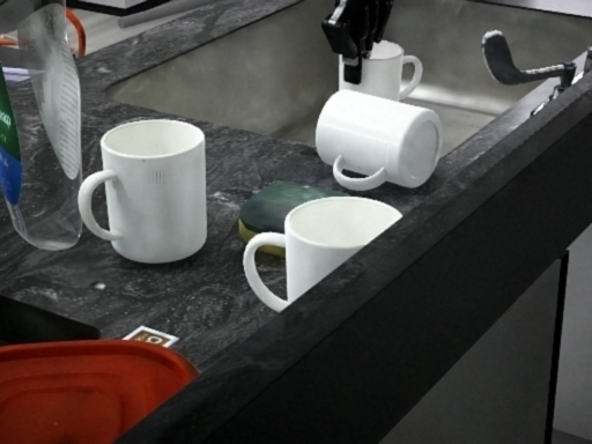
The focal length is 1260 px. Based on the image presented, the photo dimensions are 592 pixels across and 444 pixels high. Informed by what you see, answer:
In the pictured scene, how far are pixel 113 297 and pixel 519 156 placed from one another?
0.304 metres

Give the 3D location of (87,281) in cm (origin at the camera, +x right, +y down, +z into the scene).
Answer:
(-15.4, 4.4, 93.0)

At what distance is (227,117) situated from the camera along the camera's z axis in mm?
1520

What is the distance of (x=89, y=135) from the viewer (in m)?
1.194

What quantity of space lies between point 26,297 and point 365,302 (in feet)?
1.049

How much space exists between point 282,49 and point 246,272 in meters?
0.804

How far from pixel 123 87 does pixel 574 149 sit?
573mm

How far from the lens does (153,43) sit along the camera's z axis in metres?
1.454

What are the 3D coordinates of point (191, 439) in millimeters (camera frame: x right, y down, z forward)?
(-48, 99, 575)

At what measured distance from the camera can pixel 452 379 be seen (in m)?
1.097

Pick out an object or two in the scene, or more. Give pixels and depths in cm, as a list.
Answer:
- faucet handle (493, 59): 111.9 cm
- white mug (138, 183): 91.9 cm

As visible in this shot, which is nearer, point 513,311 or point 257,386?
point 257,386

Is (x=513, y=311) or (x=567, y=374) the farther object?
(x=567, y=374)

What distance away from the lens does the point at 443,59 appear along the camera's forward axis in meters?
1.659

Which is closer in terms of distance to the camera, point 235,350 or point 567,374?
point 235,350

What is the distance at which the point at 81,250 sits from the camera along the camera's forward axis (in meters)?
0.976

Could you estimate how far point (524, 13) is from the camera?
157.7 cm

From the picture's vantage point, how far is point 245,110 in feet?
5.090
